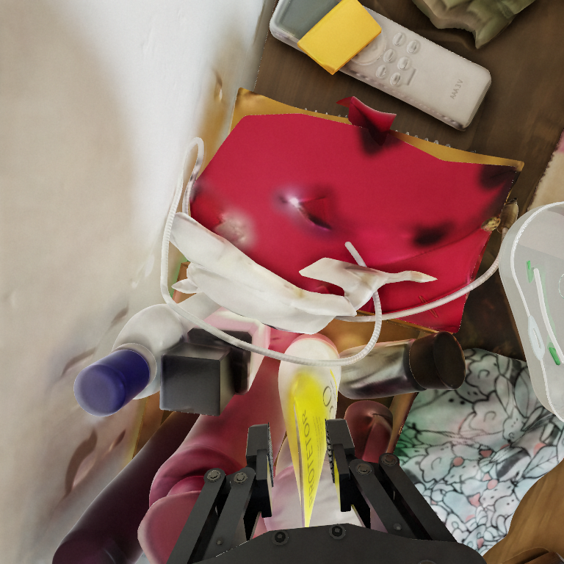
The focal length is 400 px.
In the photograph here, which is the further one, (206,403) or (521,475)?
(521,475)

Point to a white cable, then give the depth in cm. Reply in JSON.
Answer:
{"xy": [279, 355], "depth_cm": 22.8}

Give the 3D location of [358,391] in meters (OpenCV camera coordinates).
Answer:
(0.059, 0.084, 0.305)

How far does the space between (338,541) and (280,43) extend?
34.5 cm

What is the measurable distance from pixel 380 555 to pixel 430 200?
0.210m

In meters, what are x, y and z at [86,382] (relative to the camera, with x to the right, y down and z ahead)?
(-0.091, 0.047, 0.184)

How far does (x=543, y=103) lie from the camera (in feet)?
1.014

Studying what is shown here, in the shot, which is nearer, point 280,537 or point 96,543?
point 280,537

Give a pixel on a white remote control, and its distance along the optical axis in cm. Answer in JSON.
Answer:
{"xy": [400, 57], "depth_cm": 30.3}

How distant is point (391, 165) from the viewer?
259 mm

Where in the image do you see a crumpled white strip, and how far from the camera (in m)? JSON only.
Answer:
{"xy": [260, 289], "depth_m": 0.265}

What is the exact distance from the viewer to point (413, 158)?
257 mm

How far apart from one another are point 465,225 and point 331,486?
0.663ft

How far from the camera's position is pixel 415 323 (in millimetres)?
274

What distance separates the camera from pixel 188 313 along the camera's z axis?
23.3 centimetres

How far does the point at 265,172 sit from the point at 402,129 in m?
0.132

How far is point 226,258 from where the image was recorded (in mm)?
263

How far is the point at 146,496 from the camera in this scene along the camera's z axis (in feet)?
0.841

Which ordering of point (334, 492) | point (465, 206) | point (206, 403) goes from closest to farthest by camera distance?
point (206, 403) < point (465, 206) < point (334, 492)

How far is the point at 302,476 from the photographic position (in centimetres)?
17.8
